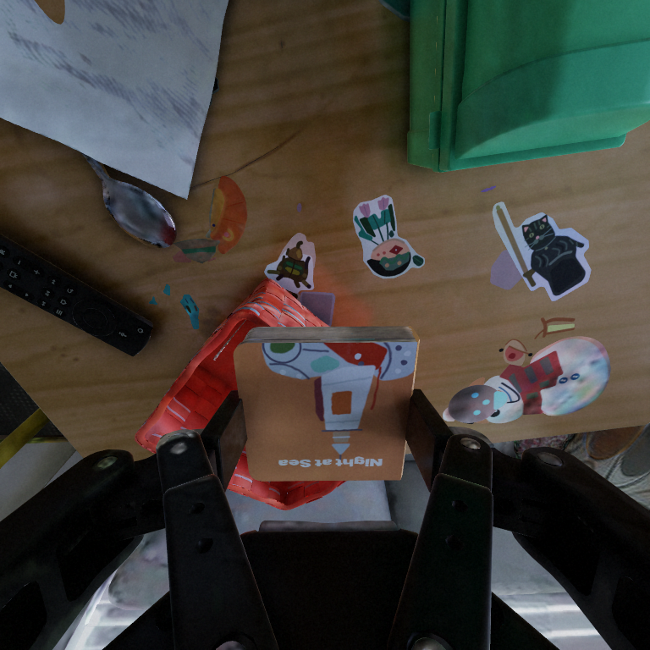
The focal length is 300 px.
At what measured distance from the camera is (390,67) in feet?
0.555

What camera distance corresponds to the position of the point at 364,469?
0.442 feet

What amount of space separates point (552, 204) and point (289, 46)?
195 millimetres

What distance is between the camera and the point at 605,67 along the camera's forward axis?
90 mm

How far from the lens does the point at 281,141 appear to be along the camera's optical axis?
0.612 feet

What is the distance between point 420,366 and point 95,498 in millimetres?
244

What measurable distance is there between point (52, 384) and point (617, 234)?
1.603ft

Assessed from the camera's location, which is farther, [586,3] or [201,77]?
[201,77]

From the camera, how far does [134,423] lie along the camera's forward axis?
303 millimetres

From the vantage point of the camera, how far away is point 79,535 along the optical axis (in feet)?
0.256

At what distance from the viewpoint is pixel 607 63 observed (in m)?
0.090

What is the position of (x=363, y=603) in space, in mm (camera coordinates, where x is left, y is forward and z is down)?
(-6, 48, 46)

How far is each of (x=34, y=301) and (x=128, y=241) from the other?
0.085m

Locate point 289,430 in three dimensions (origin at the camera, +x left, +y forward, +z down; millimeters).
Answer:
(15, 126, 45)

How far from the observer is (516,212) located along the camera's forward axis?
0.678 feet

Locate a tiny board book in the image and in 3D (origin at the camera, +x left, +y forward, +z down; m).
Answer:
(328,407), at (-0.002, 0.122, 0.034)

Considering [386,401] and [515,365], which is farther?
[515,365]

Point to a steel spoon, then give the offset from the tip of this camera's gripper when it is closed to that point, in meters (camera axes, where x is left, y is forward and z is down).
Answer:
[150,224], offset (0.118, 0.061, -0.104)
